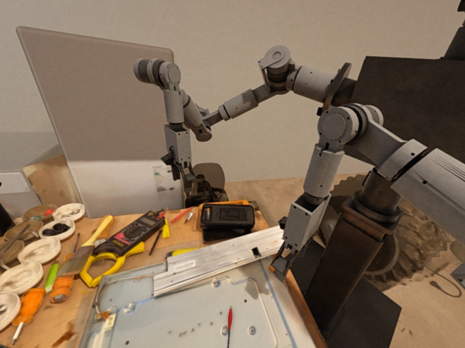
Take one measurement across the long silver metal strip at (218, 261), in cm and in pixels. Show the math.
Actual span: about 8.2 cm
Edge pixels: (212, 244), (222, 272)
Span in pixels = sqrt((222 - 212)^2 + (272 - 244)^2) = 30 px
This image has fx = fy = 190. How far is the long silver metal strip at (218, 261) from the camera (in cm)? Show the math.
Distance from the camera = focal length * actual span / span in pixels = 190 * 8.2 / 30 = 51.9 cm
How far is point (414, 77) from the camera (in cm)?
41.0
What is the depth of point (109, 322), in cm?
37.7
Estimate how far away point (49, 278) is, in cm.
45.0
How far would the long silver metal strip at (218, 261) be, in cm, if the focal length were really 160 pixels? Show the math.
Distance from the camera = focal length * actual span / span in pixels = 160 * 8.2 / 30 = 43.7 cm
